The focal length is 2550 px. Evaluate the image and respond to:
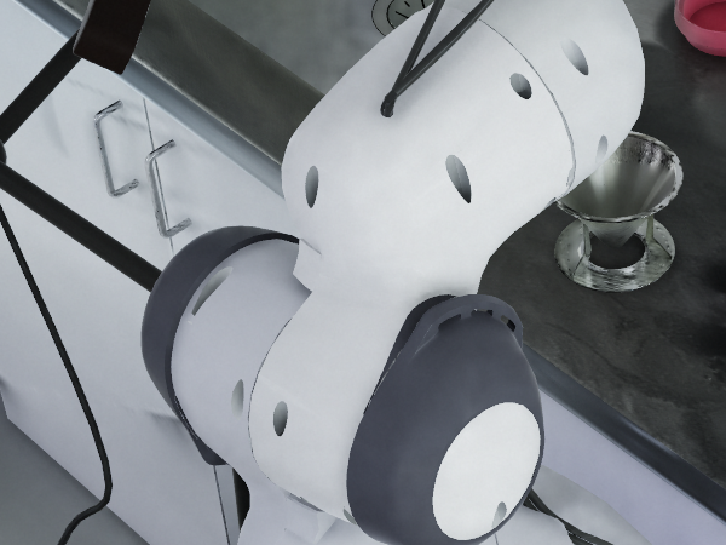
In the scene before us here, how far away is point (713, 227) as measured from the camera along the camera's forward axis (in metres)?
2.079

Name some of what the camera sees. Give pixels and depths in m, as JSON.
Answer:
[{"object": "red lid", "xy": [715, 13], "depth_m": 2.274}, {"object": "metal coffee dripper", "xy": [655, 166], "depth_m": 2.035}]

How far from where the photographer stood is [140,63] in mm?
2301

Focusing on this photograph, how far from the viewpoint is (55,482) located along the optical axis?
311.3cm

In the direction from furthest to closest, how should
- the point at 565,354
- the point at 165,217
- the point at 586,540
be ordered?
1. the point at 165,217
2. the point at 565,354
3. the point at 586,540

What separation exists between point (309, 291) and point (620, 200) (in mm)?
914

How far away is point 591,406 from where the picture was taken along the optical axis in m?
1.969

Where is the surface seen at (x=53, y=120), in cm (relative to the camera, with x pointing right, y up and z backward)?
(-30.9, 15.1, -256.5)

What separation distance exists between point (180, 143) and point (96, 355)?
0.524 meters

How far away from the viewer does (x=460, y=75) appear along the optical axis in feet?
3.767

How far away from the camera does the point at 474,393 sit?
1.121m

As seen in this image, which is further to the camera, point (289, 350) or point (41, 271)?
point (41, 271)

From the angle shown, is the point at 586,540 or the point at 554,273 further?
the point at 554,273

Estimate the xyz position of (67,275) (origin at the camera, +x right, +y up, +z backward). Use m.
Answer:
(-0.318, -0.003, -2.761)

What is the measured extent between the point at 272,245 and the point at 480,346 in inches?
5.49

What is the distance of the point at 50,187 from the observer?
2.666 m

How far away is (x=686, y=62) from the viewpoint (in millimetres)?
2236

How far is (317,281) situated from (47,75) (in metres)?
0.598
